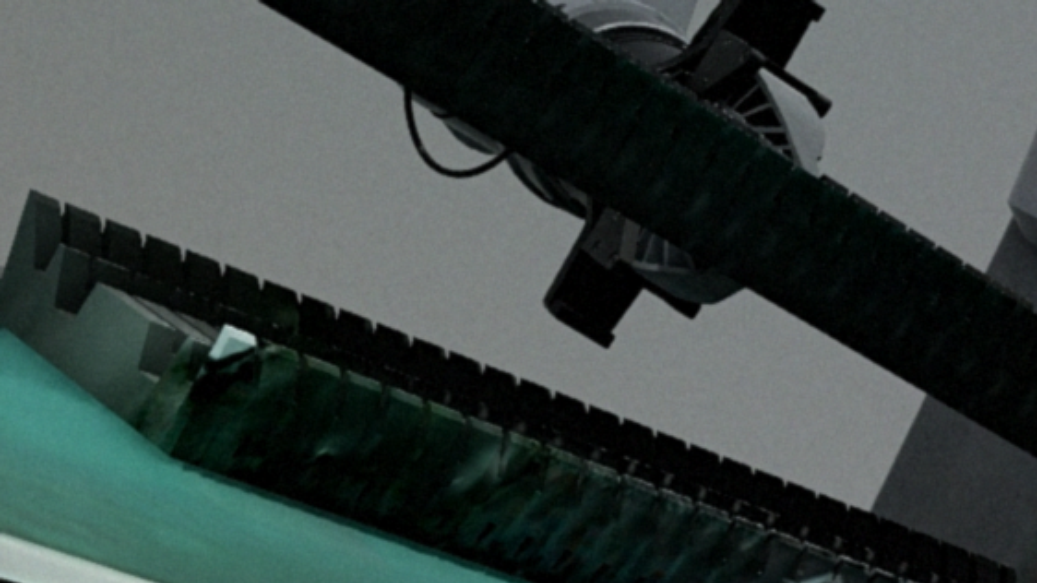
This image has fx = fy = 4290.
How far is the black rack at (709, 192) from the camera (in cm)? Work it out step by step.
True span ≈ 4.0 cm
Edge pixels: (749, 289), (815, 177)
Apparent span = √((815 − 749)² + (289 − 177)²) = 130 px
Depth = focal length × true span ÷ apparent span = 4290 × 4.0 ÷ 130 = 132.0 cm
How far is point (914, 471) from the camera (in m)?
1.717
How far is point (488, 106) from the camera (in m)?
1.236
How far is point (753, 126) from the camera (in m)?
1.455
